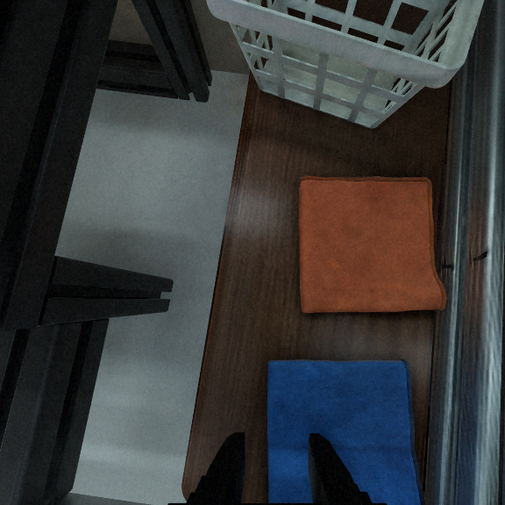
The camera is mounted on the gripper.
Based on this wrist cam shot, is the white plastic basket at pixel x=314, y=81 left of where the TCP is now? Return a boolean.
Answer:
false
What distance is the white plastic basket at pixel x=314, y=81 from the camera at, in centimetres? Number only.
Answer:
17.4
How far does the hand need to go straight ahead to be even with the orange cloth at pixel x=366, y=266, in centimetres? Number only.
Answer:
1.2
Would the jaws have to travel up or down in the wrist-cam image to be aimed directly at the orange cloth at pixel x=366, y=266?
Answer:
up
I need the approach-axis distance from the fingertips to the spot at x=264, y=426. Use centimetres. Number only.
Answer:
1.8
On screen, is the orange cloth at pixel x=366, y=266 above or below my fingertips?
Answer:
above
